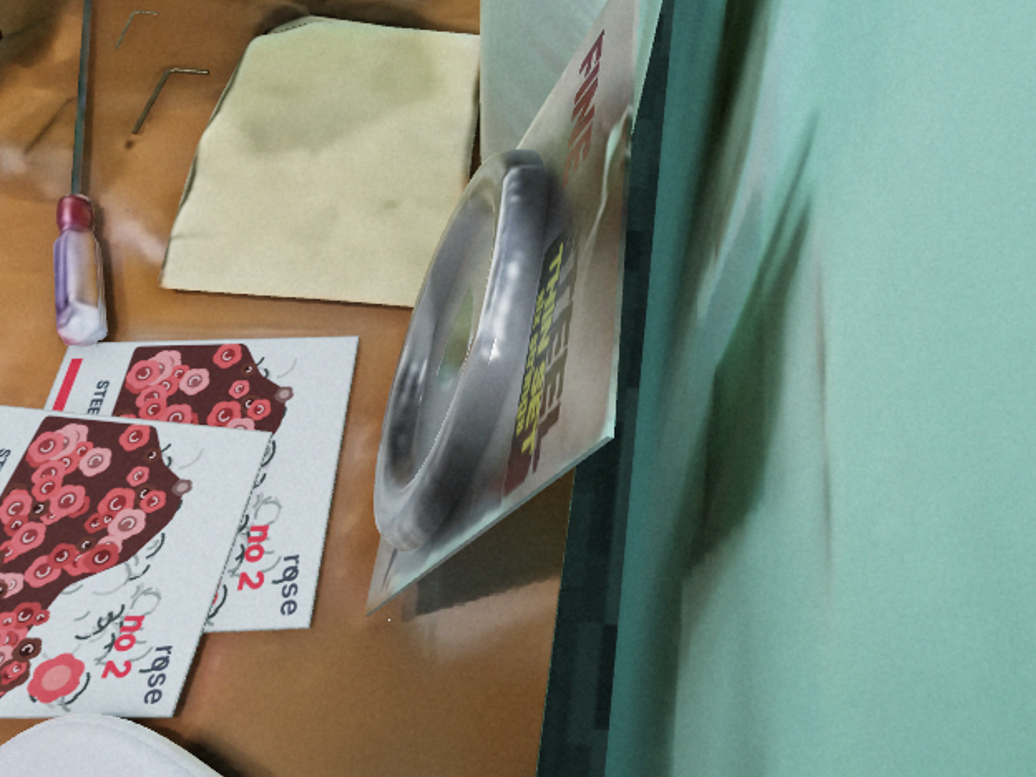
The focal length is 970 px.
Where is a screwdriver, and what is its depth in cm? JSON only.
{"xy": [73, 299], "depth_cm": 31.3}
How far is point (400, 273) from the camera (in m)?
0.34
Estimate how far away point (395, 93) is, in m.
0.39
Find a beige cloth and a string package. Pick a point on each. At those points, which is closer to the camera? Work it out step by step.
Beige cloth: at (364, 156), depth ≈ 36.8 cm
String package: at (32, 560), depth ≈ 27.6 cm
Comparison: 27.6 < 36.8
Answer: string package
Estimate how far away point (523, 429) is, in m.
0.19
